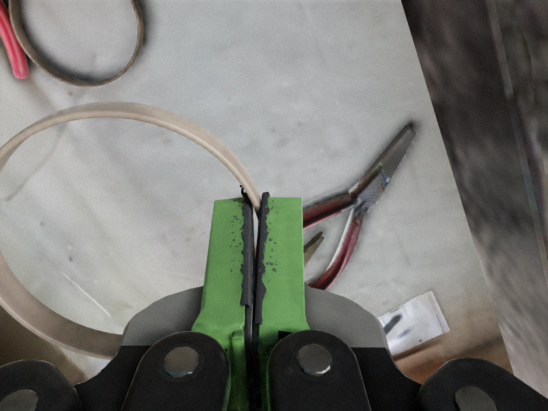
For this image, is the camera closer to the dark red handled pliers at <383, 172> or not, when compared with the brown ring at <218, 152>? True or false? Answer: false
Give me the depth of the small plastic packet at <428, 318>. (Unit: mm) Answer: The small plastic packet at <428, 318> lies at roughly 319 mm from the camera.
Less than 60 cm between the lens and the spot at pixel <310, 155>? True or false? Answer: true
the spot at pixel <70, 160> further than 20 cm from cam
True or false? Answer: true
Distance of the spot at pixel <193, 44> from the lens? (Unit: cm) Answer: The spot at pixel <193, 44> has a depth from the camera of 22.6 cm.
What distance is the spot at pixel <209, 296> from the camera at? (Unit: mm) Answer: The spot at pixel <209, 296> is at a depth of 67 mm.
